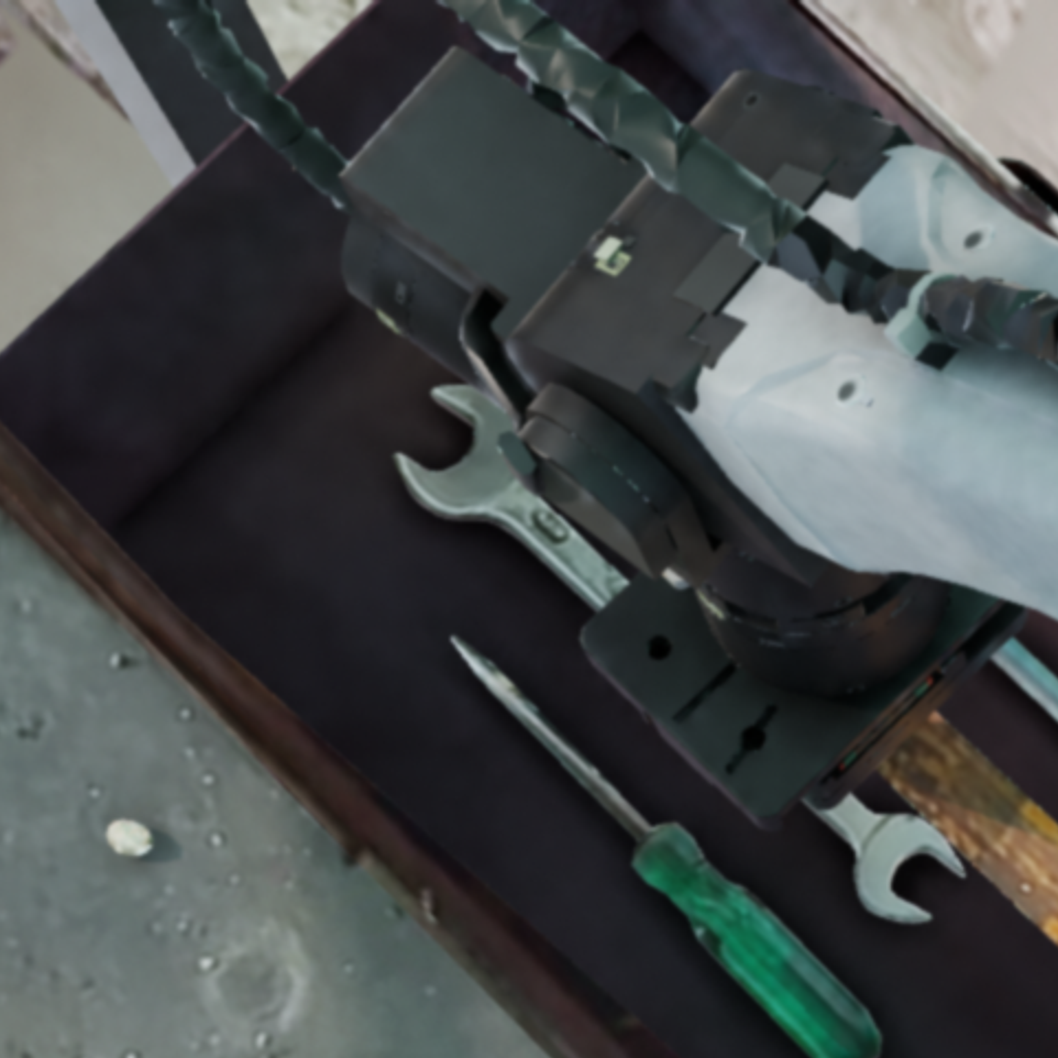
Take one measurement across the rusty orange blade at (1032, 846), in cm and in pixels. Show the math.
Physical size ≈ 2.2 cm
Endpoints: (996, 886), (1055, 823)
Apparent size = √((1055 − 996)² + (886 − 823)²) = 86 px
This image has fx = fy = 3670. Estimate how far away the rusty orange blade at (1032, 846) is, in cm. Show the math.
Depth = focal length × physical size ÷ apparent size = 3670 × 2.2 ÷ 86 = 93.9 cm
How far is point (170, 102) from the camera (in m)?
1.225
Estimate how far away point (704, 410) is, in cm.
63.0
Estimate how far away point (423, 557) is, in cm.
104.3
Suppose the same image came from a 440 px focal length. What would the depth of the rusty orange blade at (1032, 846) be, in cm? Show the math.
Depth = focal length × physical size ÷ apparent size = 440 × 2.2 ÷ 86 = 11.3 cm
